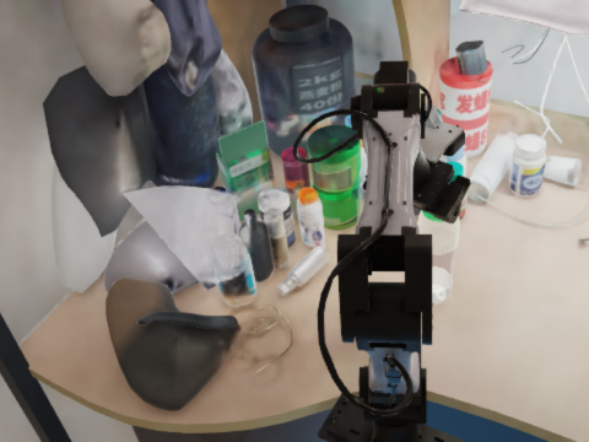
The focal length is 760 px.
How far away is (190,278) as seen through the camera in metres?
1.339

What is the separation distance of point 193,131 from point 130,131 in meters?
0.121

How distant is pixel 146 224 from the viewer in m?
1.365

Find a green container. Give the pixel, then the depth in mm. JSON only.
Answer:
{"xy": [339, 178], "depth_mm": 1336}

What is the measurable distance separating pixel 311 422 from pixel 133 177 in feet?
2.307

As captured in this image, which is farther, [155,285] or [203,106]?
[203,106]

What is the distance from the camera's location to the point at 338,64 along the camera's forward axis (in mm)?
1458

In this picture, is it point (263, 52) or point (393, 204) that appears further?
point (263, 52)

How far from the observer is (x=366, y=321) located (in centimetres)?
76.0

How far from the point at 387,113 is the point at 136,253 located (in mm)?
625

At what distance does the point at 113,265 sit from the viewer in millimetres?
1304

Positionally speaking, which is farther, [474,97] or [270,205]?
[474,97]

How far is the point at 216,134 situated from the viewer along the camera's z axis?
145.6cm

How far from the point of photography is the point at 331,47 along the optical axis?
1439 millimetres

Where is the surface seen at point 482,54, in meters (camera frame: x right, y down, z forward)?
(0.344, -0.304, 1.403)

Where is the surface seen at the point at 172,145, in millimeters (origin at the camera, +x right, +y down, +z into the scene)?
(-220, -136, 1367)

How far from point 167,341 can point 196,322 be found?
0.178 ft

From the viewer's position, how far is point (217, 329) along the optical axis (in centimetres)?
121.1
